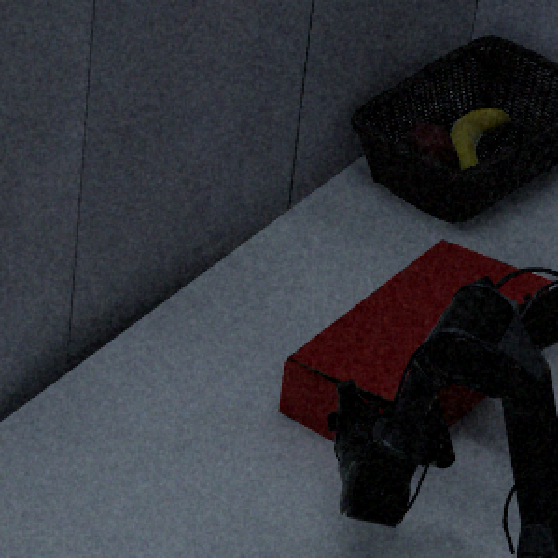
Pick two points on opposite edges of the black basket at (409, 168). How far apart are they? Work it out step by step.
True span ~ 19.8 cm
Opposite edges: (438, 60), (515, 188)
Apparent span = sqrt((515 - 438)**2 + (188 - 60)**2) = 149 px
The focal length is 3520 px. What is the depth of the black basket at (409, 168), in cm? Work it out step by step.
Distance = focal length * true span / apparent span = 3520 * 19.8 / 149 = 467.8 cm
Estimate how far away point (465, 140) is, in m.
4.428
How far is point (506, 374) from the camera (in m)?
3.477
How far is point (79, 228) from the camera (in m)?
3.991
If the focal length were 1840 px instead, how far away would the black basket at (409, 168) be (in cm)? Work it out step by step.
Distance = focal length * true span / apparent span = 1840 * 19.8 / 149 = 244.5 cm
